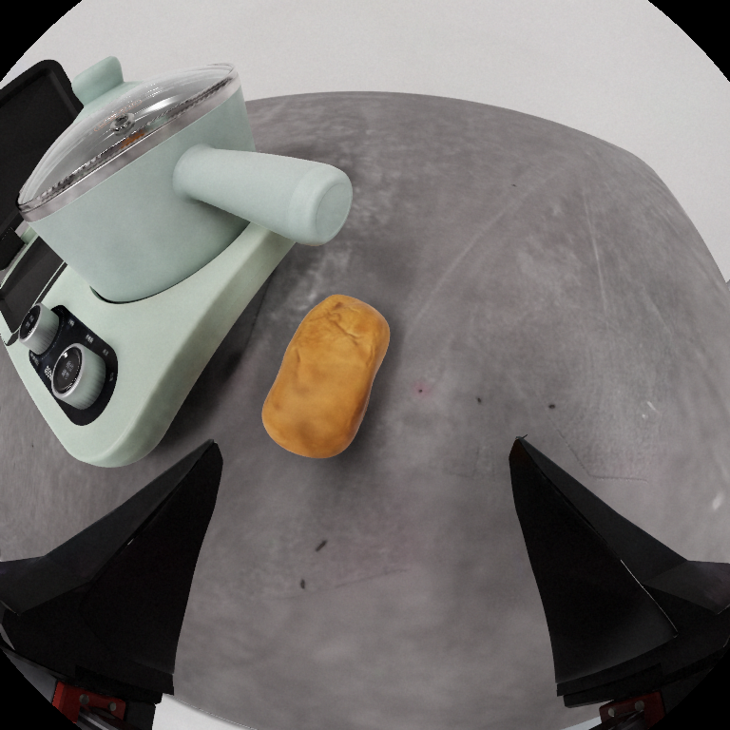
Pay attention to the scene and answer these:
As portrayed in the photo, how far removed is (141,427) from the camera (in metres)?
0.13

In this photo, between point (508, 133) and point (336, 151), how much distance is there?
25.6cm

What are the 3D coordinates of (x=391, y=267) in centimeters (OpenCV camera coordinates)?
(1.9, -7.3, 22.9)

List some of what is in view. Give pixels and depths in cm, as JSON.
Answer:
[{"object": "orange brown potato", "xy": [307, 416], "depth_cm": 13.2}, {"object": "clear lid", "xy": [154, 102], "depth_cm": 8.7}, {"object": "green small pot", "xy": [202, 198], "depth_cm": 11.6}]

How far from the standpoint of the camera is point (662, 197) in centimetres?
30.8

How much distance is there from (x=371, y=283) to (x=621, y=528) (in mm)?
207

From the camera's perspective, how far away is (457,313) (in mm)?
212

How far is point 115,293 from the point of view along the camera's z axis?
150 mm

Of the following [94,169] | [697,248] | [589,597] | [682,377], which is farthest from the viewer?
[697,248]

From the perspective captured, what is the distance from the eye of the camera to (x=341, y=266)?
23.1 cm

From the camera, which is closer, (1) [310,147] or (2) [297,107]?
(1) [310,147]

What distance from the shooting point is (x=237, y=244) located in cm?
16.9

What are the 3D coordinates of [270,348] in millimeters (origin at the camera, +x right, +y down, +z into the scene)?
(-63, -11, 204)

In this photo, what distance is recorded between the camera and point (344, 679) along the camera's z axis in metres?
0.12

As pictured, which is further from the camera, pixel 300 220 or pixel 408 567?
pixel 408 567

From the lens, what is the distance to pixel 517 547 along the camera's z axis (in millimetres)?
149

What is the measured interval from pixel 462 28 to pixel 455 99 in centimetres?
13.6

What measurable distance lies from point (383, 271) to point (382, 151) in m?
0.19
